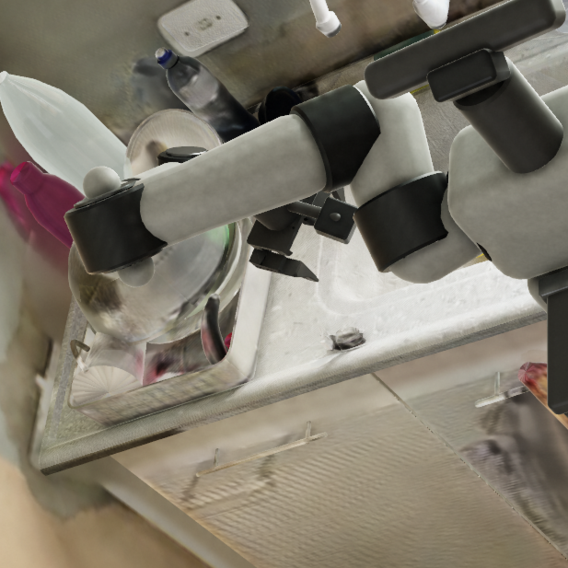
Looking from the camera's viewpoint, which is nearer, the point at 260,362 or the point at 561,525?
the point at 260,362

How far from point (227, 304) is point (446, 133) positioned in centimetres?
38.9

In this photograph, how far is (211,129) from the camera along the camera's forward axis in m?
2.42

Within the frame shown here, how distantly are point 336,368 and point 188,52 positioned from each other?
60.9 centimetres

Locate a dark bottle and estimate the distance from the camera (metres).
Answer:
(193, 76), 2.374 metres

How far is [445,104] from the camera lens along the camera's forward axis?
2313 millimetres

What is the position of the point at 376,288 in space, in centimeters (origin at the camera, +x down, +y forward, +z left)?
(0.6, 227.8, -12.6)

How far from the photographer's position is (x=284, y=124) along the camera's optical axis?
1.55m

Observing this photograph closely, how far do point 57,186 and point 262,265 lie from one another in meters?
0.58

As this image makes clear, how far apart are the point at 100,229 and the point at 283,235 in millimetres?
449

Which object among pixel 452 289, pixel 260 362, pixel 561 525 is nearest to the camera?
pixel 452 289

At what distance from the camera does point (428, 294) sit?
6.876ft

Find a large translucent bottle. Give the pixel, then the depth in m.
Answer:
[83, 145], 2.444 m

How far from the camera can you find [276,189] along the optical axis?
1.55m

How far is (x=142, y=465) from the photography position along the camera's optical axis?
94.53 inches

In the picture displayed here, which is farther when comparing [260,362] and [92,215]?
[260,362]

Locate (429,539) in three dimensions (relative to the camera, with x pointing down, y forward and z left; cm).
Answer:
(37.6, 248.0, -21.4)

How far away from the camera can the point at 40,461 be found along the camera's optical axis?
235.8cm

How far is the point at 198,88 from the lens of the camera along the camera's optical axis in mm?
2383
